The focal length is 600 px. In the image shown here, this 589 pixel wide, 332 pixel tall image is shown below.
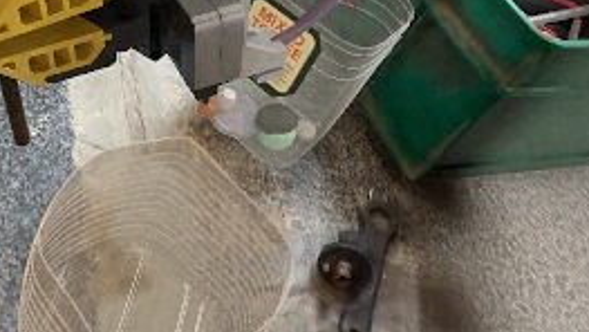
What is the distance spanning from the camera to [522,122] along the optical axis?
589 millimetres

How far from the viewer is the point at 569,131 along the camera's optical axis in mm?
644

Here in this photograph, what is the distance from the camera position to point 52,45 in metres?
0.267

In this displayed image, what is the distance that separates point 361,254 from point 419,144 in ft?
0.452

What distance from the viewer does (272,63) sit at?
0.965 ft

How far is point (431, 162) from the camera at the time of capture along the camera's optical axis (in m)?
0.599

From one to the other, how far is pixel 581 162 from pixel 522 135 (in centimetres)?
13.1

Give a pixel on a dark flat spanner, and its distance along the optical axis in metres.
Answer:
(370, 238), 0.542 metres

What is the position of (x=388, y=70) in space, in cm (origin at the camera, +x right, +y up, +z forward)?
(8.8, 9.3, 61.5)

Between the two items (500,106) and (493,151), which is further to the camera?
(493,151)

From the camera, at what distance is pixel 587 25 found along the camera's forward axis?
0.815 meters

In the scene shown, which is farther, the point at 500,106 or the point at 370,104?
the point at 370,104

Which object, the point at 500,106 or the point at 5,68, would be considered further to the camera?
the point at 500,106

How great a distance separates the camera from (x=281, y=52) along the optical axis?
0.955 feet

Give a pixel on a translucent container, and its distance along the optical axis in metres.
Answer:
[146, 220], 0.422 metres

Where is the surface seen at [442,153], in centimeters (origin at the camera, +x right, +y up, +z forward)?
(12.5, 1.4, 58.9)

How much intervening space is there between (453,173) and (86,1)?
1.439 feet

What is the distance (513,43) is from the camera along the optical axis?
497 millimetres
